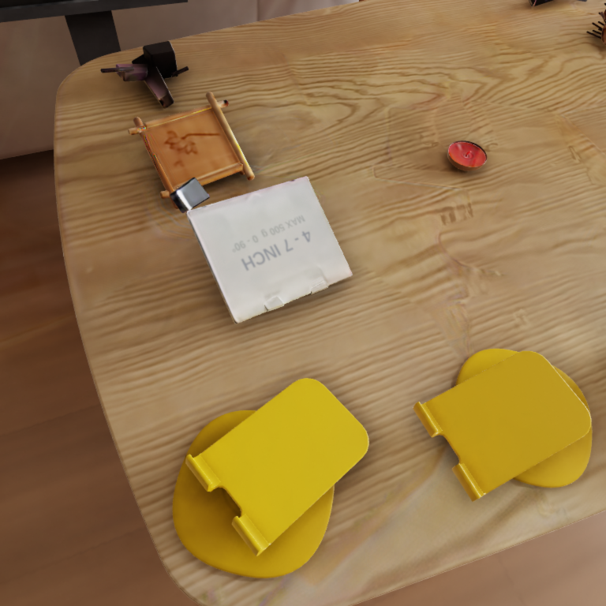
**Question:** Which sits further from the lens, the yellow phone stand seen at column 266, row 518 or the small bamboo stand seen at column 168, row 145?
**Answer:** the small bamboo stand

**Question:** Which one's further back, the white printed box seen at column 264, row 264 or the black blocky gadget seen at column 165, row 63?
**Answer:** the black blocky gadget

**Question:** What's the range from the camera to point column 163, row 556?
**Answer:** 25.9 cm

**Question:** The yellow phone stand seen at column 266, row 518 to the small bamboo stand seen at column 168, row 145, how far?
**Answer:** 29.6 cm

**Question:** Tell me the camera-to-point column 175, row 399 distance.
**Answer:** 30.6 cm

